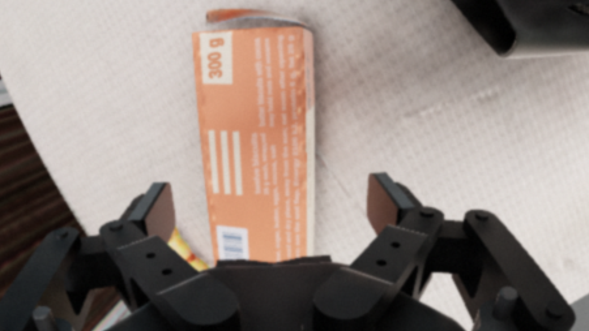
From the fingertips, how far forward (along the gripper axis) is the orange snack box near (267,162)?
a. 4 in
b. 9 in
a. 4 in
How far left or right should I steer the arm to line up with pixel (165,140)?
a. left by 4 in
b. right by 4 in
a. left by 4 in
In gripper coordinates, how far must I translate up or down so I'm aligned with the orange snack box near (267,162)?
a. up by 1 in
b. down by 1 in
b. down by 1 in
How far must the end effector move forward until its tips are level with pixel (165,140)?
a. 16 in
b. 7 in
b. 7 in
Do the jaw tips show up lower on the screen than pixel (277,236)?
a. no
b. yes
a. no
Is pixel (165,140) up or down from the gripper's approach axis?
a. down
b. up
a. down
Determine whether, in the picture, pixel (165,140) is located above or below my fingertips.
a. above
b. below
a. above
